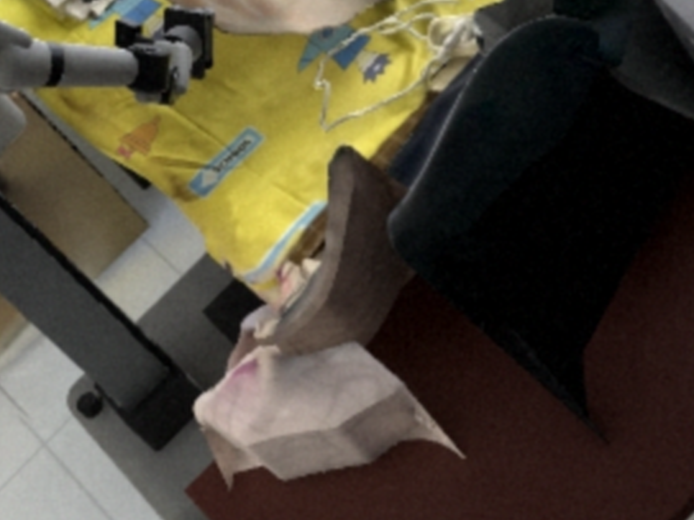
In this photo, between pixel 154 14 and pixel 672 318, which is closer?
pixel 672 318

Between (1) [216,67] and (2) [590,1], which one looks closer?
(2) [590,1]

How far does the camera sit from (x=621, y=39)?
399.0 centimetres

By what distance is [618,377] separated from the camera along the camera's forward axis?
13.151ft

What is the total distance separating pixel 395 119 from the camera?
4.335m

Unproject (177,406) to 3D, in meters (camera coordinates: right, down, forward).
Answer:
(-0.282, 0.243, 4.971)

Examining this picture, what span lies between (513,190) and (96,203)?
68.72 inches

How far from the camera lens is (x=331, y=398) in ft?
13.496

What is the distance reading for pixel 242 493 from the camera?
4.262m

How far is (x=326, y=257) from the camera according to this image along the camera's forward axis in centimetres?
414.1

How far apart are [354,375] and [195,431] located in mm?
898

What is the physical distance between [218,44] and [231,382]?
67.2 cm

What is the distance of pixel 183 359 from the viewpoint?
16.729 ft

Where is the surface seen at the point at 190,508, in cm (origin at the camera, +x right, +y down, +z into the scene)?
(-25.6, 40.8, 489.5)

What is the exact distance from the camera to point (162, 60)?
4161mm

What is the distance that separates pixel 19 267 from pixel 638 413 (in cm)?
120.1

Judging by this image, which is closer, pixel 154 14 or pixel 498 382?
pixel 498 382

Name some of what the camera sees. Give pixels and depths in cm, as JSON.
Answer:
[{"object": "pale pink cloth", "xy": [311, 413], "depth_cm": 411.3}, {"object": "brown garment", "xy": [303, 1], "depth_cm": 447.2}]
